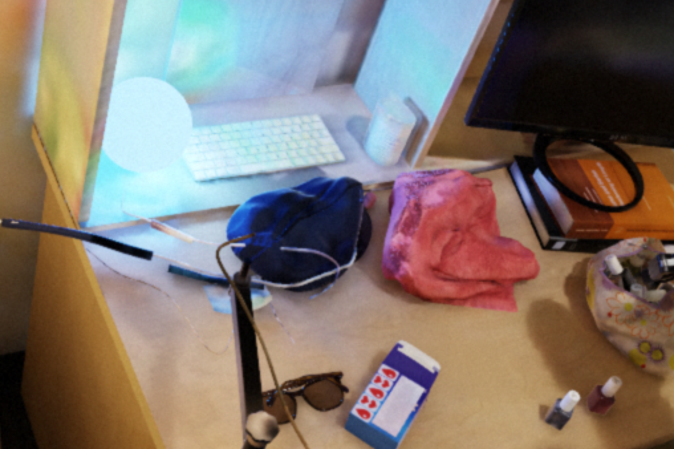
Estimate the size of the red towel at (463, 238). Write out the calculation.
Real size: about 19.9 cm
Edge pixels: (456, 305), (471, 175)
Size in pixels = sqrt((471 - 456)^2 + (305 - 175)^2) = 131 px
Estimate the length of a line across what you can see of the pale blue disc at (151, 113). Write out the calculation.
Real size: about 14.0 cm
Edge pixels: (141, 172), (157, 79)
Size in pixels = sqrt((157 - 141)^2 + (172 - 79)^2) = 94 px
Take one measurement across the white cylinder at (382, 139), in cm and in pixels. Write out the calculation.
Real size: about 6.9 cm
Edge pixels: (366, 132), (403, 149)
Size in pixels = sqrt((403 - 366)^2 + (149 - 132)^2) = 41 px
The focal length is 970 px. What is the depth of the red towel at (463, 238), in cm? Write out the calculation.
Depth = focal length * real size / size in pixels = 970 * 19.9 / 131 = 147.4 cm
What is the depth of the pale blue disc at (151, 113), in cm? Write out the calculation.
Depth = focal length * real size / size in pixels = 970 * 14.0 / 94 = 144.5 cm
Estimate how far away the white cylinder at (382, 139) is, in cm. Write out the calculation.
Depth = focal length * real size / size in pixels = 970 * 6.9 / 41 = 163.2 cm
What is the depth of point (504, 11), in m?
1.825
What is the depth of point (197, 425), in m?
1.219
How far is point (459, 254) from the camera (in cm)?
145.4
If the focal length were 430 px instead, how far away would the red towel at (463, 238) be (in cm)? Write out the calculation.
Depth = focal length * real size / size in pixels = 430 * 19.9 / 131 = 65.3 cm
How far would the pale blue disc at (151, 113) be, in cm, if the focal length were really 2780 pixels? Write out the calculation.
Depth = focal length * real size / size in pixels = 2780 * 14.0 / 94 = 414.0 cm
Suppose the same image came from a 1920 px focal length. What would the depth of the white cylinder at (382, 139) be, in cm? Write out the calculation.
Depth = focal length * real size / size in pixels = 1920 * 6.9 / 41 = 323.1 cm
